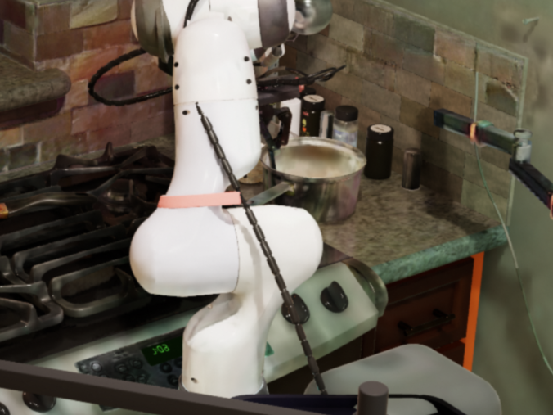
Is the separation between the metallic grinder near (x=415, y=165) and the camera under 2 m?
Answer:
no
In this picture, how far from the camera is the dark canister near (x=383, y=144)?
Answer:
3.27 m.
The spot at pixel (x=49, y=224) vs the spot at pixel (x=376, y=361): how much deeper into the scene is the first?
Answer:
Roughly 0.44 m.
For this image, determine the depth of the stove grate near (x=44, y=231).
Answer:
About 2.97 m.
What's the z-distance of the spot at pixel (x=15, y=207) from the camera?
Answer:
Approximately 2.90 m.
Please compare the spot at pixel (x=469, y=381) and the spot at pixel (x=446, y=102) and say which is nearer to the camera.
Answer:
The spot at pixel (x=469, y=381) is nearer the lens.
